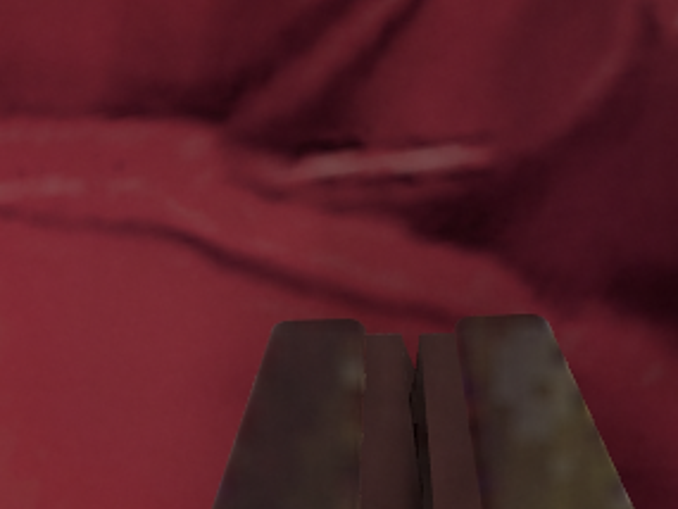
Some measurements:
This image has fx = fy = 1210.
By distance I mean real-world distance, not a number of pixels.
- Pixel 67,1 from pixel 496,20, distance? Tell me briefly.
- Somewhere around 4 cm.
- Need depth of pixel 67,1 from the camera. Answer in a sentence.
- It's about 10 cm away.
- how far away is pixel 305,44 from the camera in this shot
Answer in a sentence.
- It's roughly 10 cm from the lens.
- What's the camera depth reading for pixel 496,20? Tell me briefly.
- 10 cm, roughly.
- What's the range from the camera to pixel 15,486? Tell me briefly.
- Estimated at 10 cm.
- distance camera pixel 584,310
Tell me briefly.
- 9 cm or so.
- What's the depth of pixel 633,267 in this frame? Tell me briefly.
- Depth: 10 cm.
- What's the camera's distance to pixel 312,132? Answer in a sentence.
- I'd say 10 cm.
